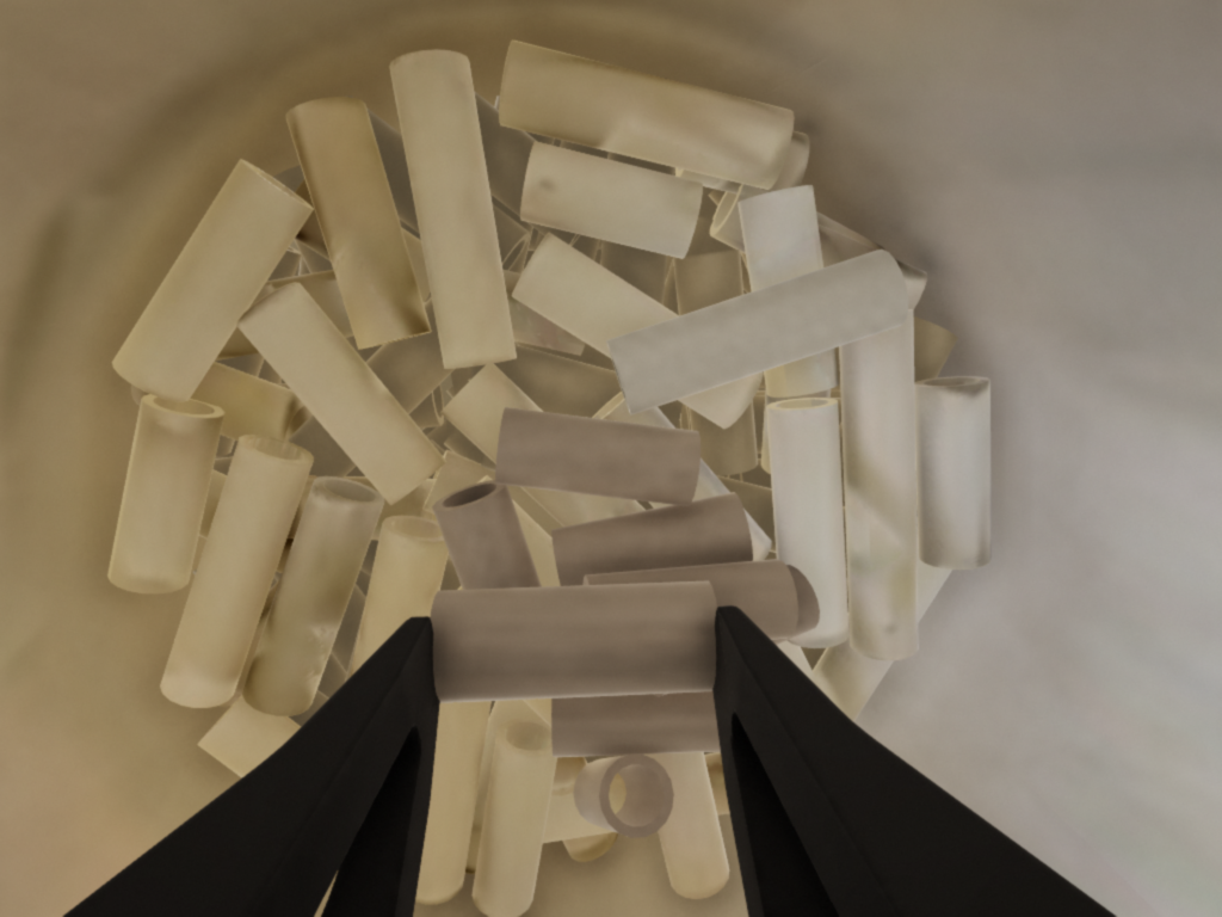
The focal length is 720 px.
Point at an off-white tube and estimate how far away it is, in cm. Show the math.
Position in the image: (658, 201)
Edge pixels: (525, 179), (696, 222)
Size in pixels = √((696 - 525)² + (222 - 179)²) = 176 px
Physical size ≈ 3.8 cm
Distance from the camera = focal length · physical size / size in pixels = 720 · 3.8 / 176 = 15.5 cm
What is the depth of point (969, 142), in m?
0.138
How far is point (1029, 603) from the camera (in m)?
0.179
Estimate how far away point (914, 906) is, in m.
0.050
